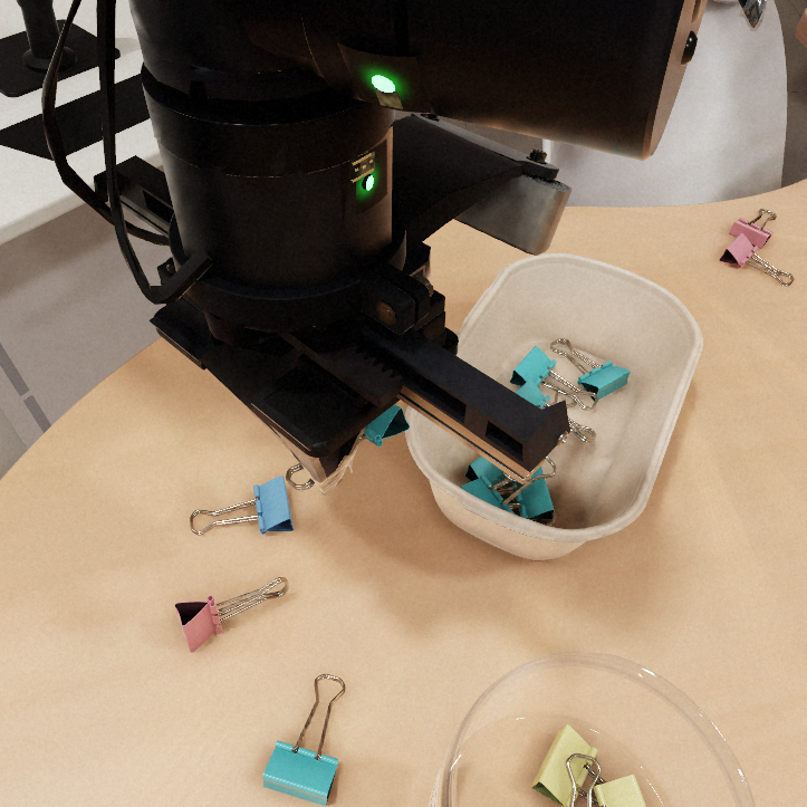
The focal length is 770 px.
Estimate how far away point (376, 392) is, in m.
0.19
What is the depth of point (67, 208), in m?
0.56
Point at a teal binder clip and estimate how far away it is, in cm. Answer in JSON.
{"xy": [527, 505], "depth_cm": 37.7}
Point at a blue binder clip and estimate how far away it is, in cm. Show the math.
Location: (276, 515)
Opposite edges: (189, 520), (288, 502)
Size in pixels = sqrt((288 - 189)^2 + (520 - 502)^2) = 101 px
Actual size ≈ 4.9 cm
Distance from the camera = focal length * actual size / size in pixels = 770 * 4.9 / 101 = 37.4 cm
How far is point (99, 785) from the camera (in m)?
0.29
